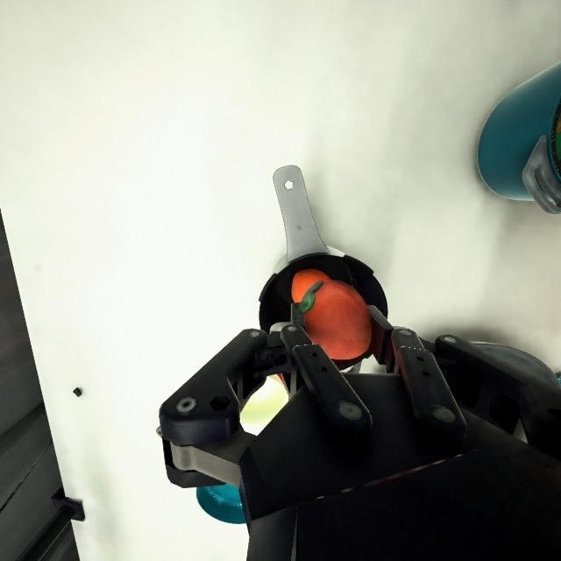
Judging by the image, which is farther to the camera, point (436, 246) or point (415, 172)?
point (436, 246)

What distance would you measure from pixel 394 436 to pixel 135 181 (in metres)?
0.31

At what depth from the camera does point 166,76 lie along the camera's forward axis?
0.23 m

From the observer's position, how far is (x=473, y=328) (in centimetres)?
30.3

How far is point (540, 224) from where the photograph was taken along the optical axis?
0.27 meters

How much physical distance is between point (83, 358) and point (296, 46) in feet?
1.44

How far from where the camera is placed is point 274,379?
28.6 cm

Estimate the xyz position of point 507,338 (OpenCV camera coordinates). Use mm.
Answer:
(283, 73, 306)

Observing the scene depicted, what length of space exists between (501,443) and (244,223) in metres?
0.25

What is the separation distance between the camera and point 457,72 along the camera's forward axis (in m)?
0.23

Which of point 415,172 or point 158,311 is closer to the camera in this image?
point 415,172

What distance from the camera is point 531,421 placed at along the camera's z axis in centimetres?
7.5

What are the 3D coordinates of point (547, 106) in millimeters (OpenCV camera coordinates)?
(188, -122, 172)

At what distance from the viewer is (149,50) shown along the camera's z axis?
229 millimetres

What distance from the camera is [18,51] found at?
0.23 metres

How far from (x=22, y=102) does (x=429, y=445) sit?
0.41 m

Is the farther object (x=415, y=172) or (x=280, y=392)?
(x=280, y=392)
